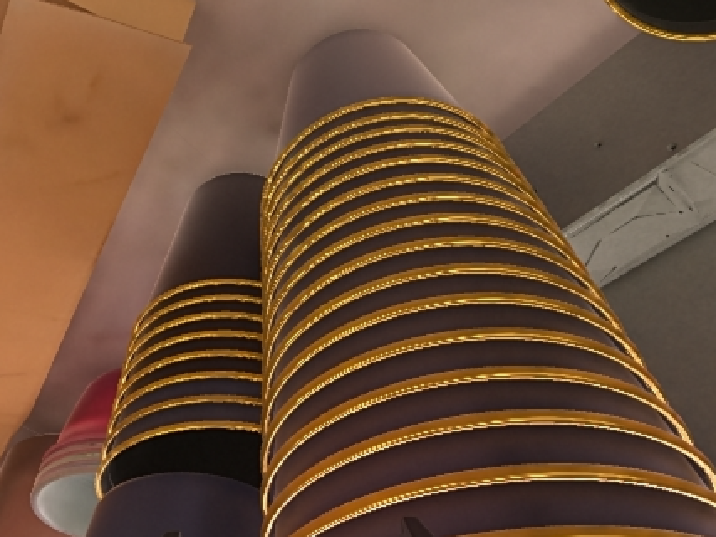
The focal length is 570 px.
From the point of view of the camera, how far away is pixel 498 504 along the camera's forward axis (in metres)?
0.247

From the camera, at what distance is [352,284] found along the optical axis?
1.155ft

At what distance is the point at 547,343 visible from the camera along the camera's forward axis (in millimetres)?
313

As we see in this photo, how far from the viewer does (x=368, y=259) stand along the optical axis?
0.351 metres

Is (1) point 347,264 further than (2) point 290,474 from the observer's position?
Yes

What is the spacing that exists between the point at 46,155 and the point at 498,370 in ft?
1.668

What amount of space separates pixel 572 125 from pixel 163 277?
0.513 m

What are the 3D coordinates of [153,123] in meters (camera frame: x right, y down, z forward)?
(-0.221, -0.155, 0.563)

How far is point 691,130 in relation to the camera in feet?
1.911

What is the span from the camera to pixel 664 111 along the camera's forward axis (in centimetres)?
61.3

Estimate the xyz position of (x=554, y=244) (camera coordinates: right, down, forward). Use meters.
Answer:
(0.120, -0.019, 0.391)

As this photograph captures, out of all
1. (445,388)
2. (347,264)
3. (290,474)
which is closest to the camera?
(445,388)

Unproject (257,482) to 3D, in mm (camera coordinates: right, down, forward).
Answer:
(-128, 247, 689)

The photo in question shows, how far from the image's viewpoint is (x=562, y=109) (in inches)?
28.16

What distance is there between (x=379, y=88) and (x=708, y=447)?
1.376ft

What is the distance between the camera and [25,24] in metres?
0.450

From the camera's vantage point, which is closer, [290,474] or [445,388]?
[445,388]

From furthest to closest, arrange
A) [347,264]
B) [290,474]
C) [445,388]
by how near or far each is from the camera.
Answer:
[347,264], [290,474], [445,388]

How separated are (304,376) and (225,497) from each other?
0.208 metres

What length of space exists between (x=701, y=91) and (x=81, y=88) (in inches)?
23.82

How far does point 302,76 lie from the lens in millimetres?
642

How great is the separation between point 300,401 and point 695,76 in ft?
1.747
